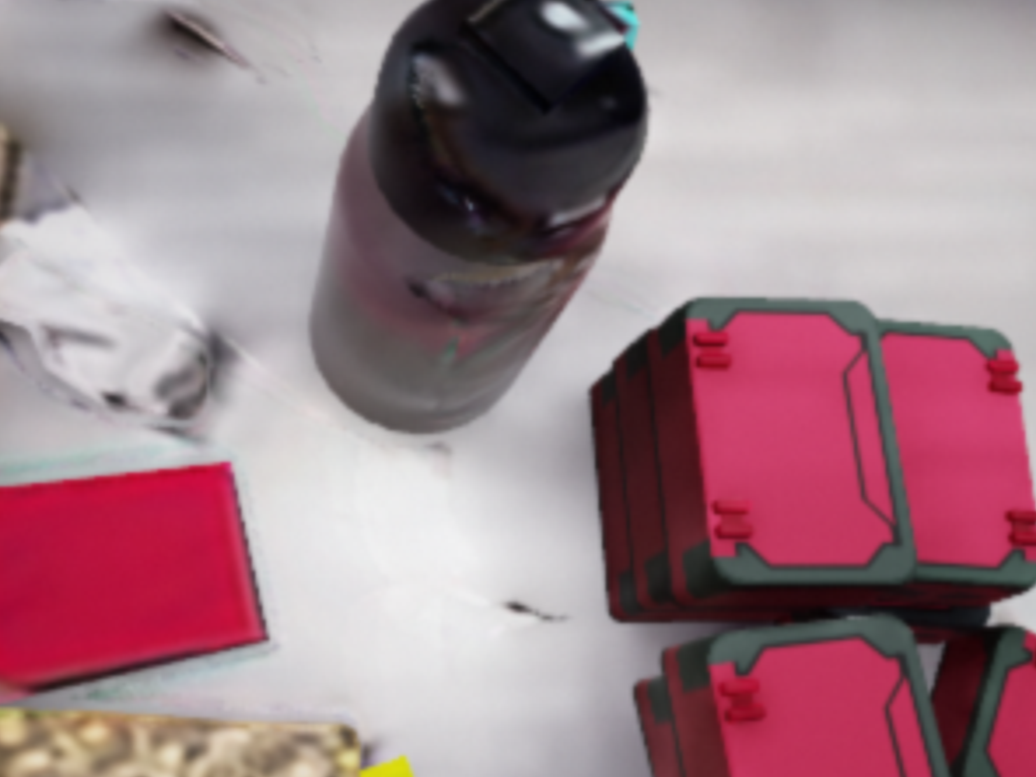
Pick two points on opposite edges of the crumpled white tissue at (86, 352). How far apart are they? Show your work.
Real size ≈ 3.8 cm
Opposite edges: (70, 384), (113, 301)
Apparent size = √((113 − 70)² + (384 − 301)²) = 93 px
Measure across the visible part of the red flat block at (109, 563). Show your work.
Real size ≈ 7.8 cm
Opposite edges: (100, 476), (122, 674)
Apparent size = √((122 − 100)² + (674 − 476)²) = 199 px
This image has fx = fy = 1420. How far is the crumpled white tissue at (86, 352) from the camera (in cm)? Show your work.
Distance = focal length × real size / apparent size = 1420 × 3.8 / 93 = 58.0 cm
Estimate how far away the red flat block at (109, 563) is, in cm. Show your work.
Distance = focal length × real size / apparent size = 1420 × 7.8 / 199 = 55.7 cm
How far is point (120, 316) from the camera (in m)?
0.587
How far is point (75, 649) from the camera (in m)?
0.547
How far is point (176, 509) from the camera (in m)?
0.572
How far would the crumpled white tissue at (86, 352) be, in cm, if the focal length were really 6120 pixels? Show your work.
Distance = focal length × real size / apparent size = 6120 × 3.8 / 93 = 250.1 cm
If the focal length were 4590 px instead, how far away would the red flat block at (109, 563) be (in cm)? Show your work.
Distance = focal length × real size / apparent size = 4590 × 7.8 / 199 = 179.9 cm
